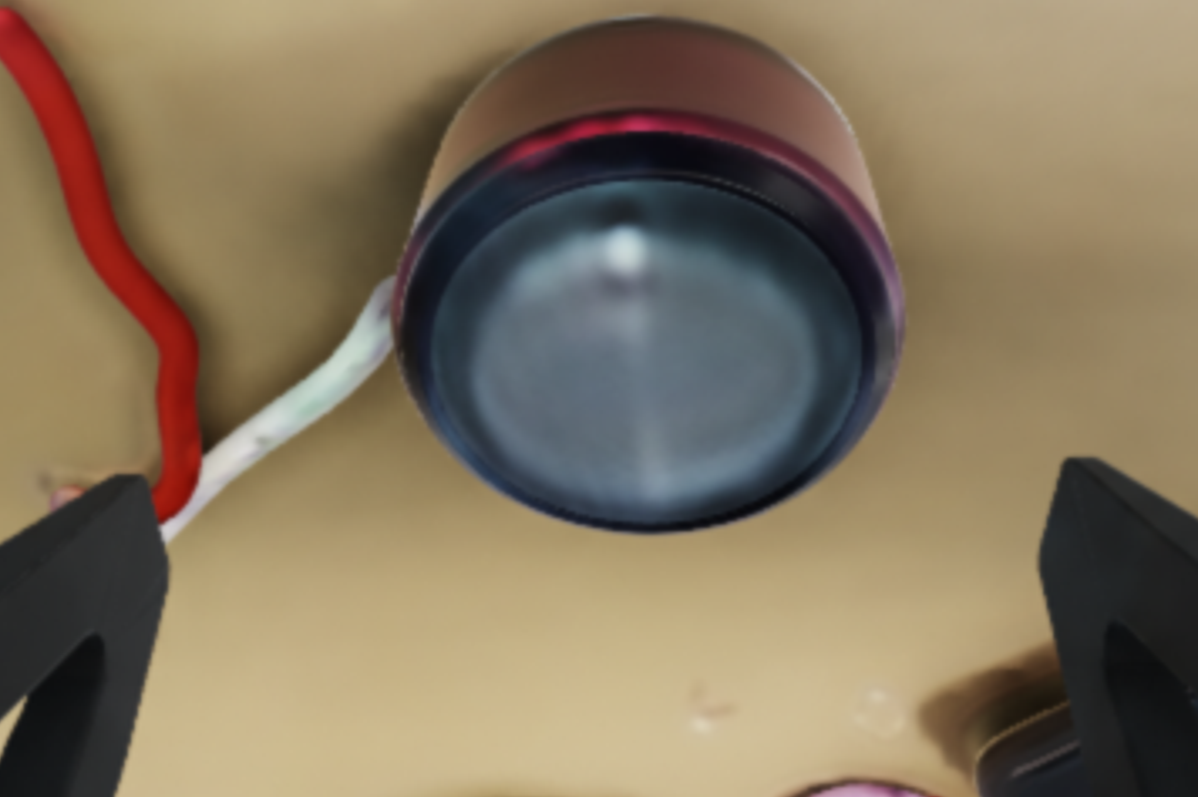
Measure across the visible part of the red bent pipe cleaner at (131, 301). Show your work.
True span ≈ 8.5 cm
Endpoints: (29, 24), (198, 484)
Span in pixels = sqrt((198 - 29)^2 + (484 - 24)^2) = 490 px
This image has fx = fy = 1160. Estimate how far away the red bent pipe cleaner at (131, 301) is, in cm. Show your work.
Depth = focal length * true span / span in pixels = 1160 * 8.5 / 490 = 20.1 cm
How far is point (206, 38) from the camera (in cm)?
17.6
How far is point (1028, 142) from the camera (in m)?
0.18
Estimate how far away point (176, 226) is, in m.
0.19
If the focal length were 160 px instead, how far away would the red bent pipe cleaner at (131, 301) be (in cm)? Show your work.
Depth = focal length * true span / span in pixels = 160 * 8.5 / 490 = 2.8 cm
